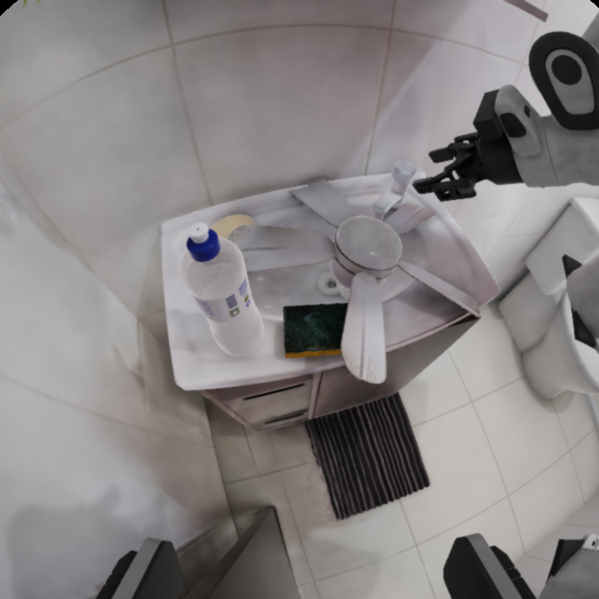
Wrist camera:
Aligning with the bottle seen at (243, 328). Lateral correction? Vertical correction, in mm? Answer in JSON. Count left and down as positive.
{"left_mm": 69, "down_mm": -34}
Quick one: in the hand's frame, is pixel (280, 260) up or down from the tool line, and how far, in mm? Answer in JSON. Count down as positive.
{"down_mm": -111}
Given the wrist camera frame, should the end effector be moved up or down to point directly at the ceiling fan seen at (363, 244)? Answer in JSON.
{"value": "up"}
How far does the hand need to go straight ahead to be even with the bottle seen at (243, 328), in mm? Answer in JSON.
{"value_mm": 261}
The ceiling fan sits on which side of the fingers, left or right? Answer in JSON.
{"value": "right"}
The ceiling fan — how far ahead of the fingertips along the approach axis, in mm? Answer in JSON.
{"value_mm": 314}
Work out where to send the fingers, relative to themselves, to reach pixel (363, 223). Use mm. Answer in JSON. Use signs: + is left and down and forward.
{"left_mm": -74, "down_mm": -164, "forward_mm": 335}
